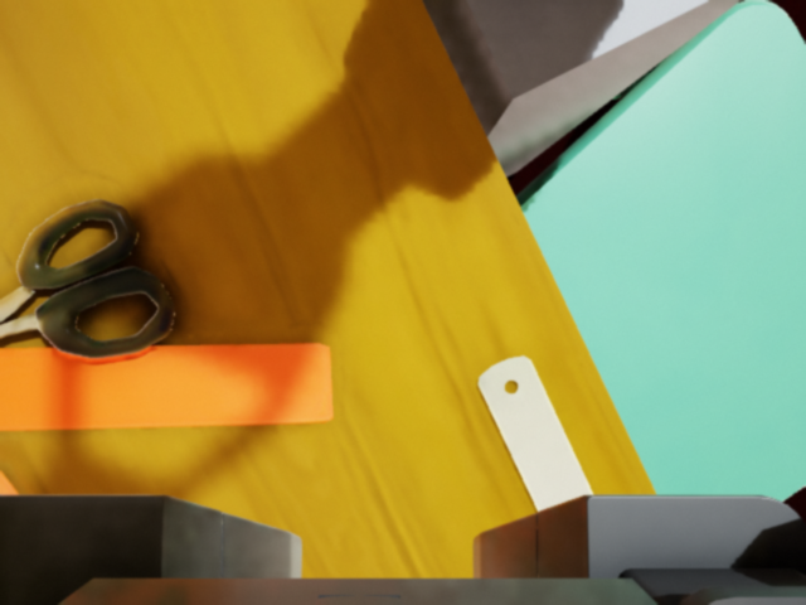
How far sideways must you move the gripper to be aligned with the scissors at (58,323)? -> left: 14.7 cm
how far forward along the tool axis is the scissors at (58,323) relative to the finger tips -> 12.7 cm
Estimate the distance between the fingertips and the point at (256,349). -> 15.9 cm
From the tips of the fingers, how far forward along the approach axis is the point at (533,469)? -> 14.5 cm
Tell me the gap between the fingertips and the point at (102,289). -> 19.3 cm
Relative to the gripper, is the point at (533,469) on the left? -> no
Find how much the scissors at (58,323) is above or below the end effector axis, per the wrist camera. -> up: 6.0 cm
